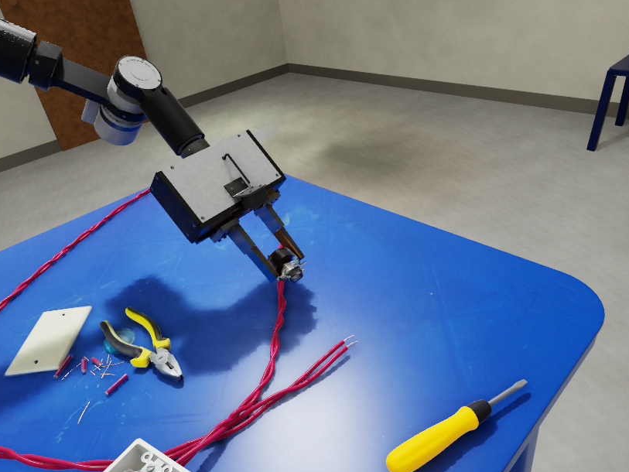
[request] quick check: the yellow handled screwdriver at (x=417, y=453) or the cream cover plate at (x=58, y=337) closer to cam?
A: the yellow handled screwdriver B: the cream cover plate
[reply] A
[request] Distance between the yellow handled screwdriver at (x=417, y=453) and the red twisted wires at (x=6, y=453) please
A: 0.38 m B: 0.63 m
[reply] A
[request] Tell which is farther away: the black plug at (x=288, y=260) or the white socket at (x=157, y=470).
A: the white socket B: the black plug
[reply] B
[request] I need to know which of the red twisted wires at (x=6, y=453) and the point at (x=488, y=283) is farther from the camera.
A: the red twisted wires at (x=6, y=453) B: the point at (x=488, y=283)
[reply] B
